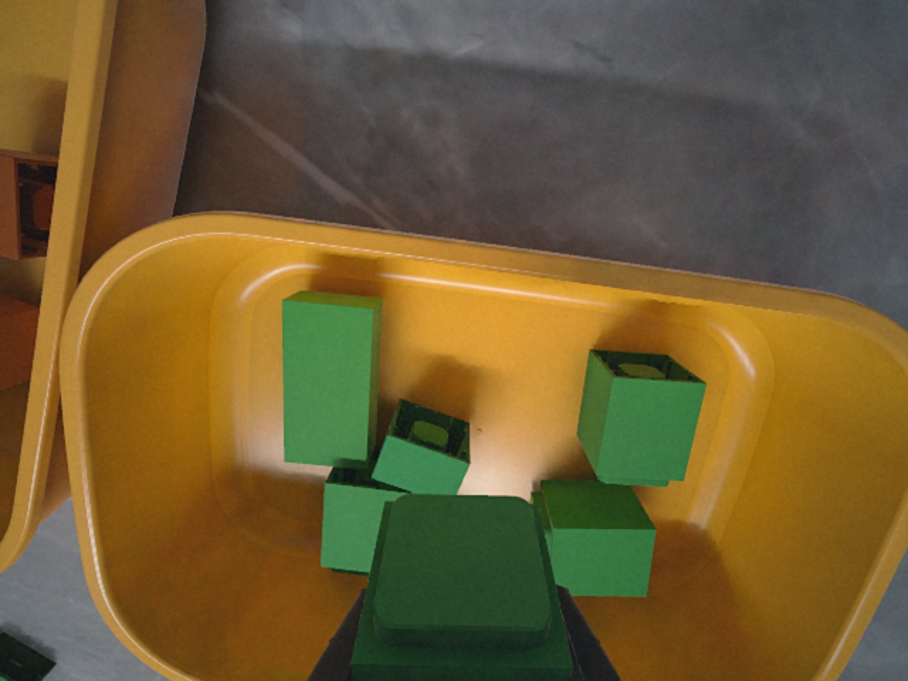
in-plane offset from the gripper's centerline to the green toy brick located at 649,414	right: 2.6 inches, up: 0.0 inches
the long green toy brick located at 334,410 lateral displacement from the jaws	left: 1.8 inches
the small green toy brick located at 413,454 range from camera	6.4 inches
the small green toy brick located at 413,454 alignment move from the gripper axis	left: 0.6 inches, down: 0.6 inches
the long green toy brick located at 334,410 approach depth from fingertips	3.2 inches
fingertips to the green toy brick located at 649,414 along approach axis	2.8 inches
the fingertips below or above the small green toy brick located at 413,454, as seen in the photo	below
